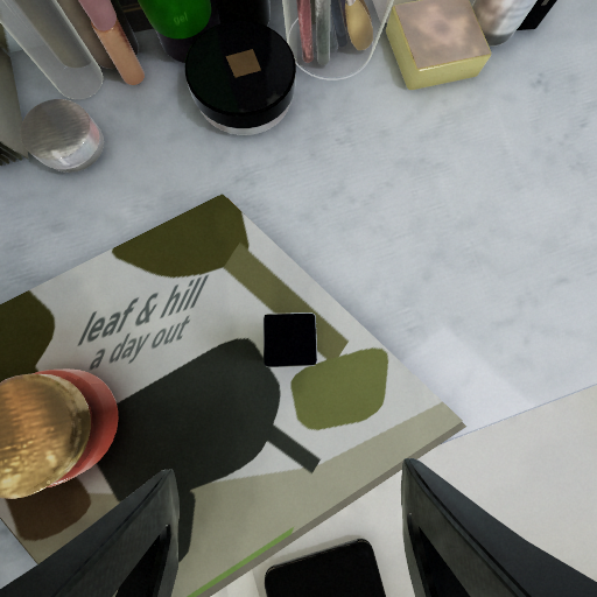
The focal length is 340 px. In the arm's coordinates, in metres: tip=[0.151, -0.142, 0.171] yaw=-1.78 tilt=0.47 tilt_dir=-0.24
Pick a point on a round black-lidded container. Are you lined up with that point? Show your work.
Round black-lidded container: at (229, 75)
Spot straight below the gripper: (288, 416)
Offset right in the image ≈ -0.032 m
Offset up in the image ≈ 0.234 m
Image right, in the arm's axes = (cos(yaw), sin(yaw)) = (cos(-1.78), sin(-1.78)) = (-0.208, -0.978)
Image up, in the arm's axes = (-sin(yaw), cos(yaw)) = (0.978, -0.208)
Move = offset right * image right + offset up * image up = -0.032 * (-0.208, -0.978) + 0.234 * (0.978, -0.208) = (0.236, -0.017) m
Goal = tip + move = (0.151, -0.142) + (0.236, -0.017) = (0.387, -0.159) m
Length of the move = sqrt(0.236^2 + (-0.017)^2) = 0.237 m
Lined up (within 0.02 m)? 0.237 >= 0.02, so no
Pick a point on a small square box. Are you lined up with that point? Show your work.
Small square box: at (458, 43)
Spot straight below the gripper: (288, 416)
Offset right in the image ≈ 0.141 m
Offset up in the image ≈ 0.264 m
Image right, in the arm's axes = (cos(yaw), sin(yaw)) = (cos(-1.78), sin(-1.78)) = (-0.208, -0.978)
Image up, in the arm's axes = (-sin(yaw), cos(yaw)) = (0.978, -0.208)
Move = offset right * image right + offset up * image up = 0.141 * (-0.208, -0.978) + 0.264 * (0.978, -0.208) = (0.229, -0.193) m
Goal = tip + move = (0.151, -0.142) + (0.229, -0.193) = (0.380, -0.335) m
Length of the move = sqrt(0.229^2 + (-0.193)^2) = 0.299 m
Lined up (within 0.02 m)? 0.299 >= 0.02, so no
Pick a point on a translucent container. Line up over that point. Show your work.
Translucent container: at (76, 64)
Spot straight below the gripper: (288, 416)
Offset right in the image ≈ -0.138 m
Offset up in the image ≈ 0.243 m
Image right, in the arm's axes = (cos(yaw), sin(yaw)) = (cos(-1.78), sin(-1.78)) = (-0.208, -0.978)
Image up, in the arm's axes = (-sin(yaw), cos(yaw)) = (0.978, -0.208)
Move = offset right * image right + offset up * image up = -0.138 * (-0.208, -0.978) + 0.243 * (0.978, -0.208) = (0.266, 0.084) m
Goal = tip + move = (0.151, -0.142) + (0.266, 0.084) = (0.417, -0.058) m
Length of the move = sqrt(0.266^2 + 0.084^2) = 0.279 m
Lined up to begin with (within 0.02 m)? 0.279 >= 0.02, so no
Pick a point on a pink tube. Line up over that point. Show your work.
Pink tube: at (116, 46)
Spot straight below the gripper: (288, 416)
Offset right in the image ≈ -0.108 m
Offset up in the image ≈ 0.251 m
Image right, in the arm's axes = (cos(yaw), sin(yaw)) = (cos(-1.78), sin(-1.78)) = (-0.208, -0.978)
Image up, in the arm's axes = (-sin(yaw), cos(yaw)) = (0.978, -0.208)
Move = offset right * image right + offset up * image up = -0.108 * (-0.208, -0.978) + 0.251 * (0.978, -0.208) = (0.268, 0.053) m
Goal = tip + move = (0.151, -0.142) + (0.268, 0.053) = (0.419, -0.089) m
Length of the move = sqrt(0.268^2 + 0.053^2) = 0.273 m
Lined up to begin with (within 0.02 m)? 0.273 >= 0.02, so no
